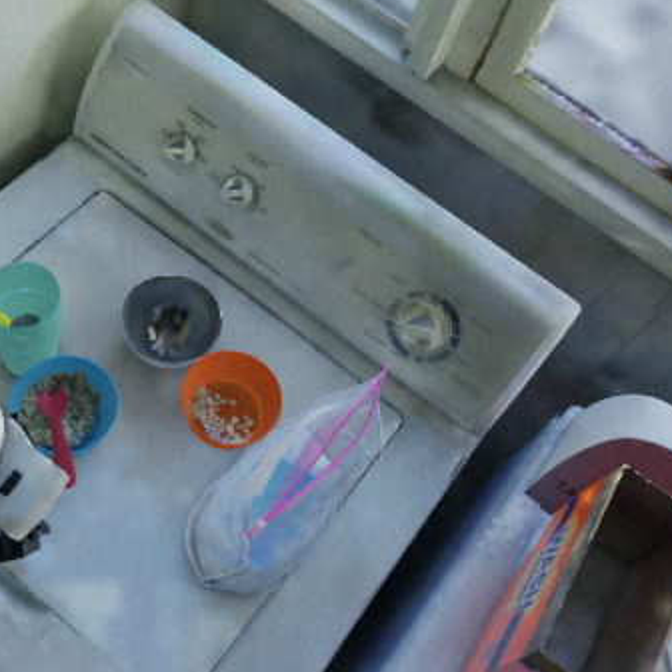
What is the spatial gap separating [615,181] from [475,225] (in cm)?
23.6

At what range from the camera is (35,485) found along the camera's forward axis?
2.449 ft

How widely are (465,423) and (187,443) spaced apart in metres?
0.343

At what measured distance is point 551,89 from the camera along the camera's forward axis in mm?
1201

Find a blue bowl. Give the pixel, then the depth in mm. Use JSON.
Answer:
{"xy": [31, 377], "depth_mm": 1076}

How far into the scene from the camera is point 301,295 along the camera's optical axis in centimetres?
121.9

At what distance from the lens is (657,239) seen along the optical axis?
1201 millimetres

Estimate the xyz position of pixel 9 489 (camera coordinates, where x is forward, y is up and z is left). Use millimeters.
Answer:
(740, -119, 256)

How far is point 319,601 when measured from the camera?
1081mm

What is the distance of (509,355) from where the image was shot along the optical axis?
1.126 meters

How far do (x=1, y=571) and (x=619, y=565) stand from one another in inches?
27.12

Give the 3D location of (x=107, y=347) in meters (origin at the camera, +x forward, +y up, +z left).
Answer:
(1.150, -0.012, 0.281)

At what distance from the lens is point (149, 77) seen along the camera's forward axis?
118.5 centimetres

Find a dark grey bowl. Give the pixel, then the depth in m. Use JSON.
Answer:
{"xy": [183, 325], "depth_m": 1.180}

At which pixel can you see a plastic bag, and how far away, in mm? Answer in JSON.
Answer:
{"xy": [257, 497], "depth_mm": 921}

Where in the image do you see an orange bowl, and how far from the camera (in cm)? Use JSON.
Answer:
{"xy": [259, 387], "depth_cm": 116.1}

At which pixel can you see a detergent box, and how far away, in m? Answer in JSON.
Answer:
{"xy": [631, 639], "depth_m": 0.998}

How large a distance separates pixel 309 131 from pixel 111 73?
28.1cm

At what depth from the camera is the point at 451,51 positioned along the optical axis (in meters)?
1.234
